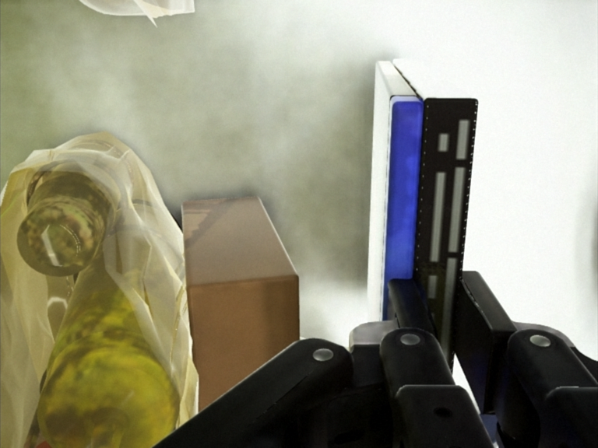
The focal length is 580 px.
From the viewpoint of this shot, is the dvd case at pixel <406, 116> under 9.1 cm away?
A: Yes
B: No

B

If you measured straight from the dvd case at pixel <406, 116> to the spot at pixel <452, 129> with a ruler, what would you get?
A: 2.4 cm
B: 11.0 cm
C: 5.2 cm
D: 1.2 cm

D

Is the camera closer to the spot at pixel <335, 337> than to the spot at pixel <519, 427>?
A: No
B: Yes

A

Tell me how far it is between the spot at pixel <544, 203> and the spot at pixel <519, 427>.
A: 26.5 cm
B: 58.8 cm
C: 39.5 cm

A

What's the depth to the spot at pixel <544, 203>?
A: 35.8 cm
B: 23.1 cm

A

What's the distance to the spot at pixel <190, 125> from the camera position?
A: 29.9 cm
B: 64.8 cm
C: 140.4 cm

A

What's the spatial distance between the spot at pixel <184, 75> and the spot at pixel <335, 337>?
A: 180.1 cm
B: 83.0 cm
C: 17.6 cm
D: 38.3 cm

C

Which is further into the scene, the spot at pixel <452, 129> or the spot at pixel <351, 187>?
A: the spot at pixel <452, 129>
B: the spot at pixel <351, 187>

B

